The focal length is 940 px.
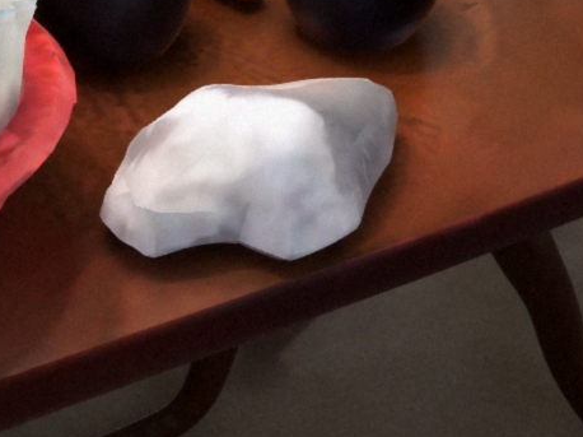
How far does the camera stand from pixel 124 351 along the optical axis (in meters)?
0.259

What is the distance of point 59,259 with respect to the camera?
27.9 centimetres

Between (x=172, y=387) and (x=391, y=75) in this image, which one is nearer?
(x=391, y=75)

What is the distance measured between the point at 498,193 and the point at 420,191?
2.6 centimetres

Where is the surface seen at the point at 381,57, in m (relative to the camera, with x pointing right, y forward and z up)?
(0.036, 0.375, 0.064)

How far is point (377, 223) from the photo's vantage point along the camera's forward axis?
0.299 metres

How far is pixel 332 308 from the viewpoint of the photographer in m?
0.295

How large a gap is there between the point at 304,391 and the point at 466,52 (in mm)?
871

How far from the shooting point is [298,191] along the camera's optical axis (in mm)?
266

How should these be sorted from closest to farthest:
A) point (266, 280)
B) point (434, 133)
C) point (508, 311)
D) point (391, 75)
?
1. point (266, 280)
2. point (434, 133)
3. point (391, 75)
4. point (508, 311)

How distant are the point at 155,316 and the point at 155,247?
2.0 centimetres

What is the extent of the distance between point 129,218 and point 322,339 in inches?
39.98

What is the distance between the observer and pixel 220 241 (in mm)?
277

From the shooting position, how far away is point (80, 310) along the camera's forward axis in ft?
0.865

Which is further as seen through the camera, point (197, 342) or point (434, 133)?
point (434, 133)

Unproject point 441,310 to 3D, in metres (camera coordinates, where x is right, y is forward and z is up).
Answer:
(0.207, 1.321, -0.127)

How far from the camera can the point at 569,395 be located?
1107 millimetres
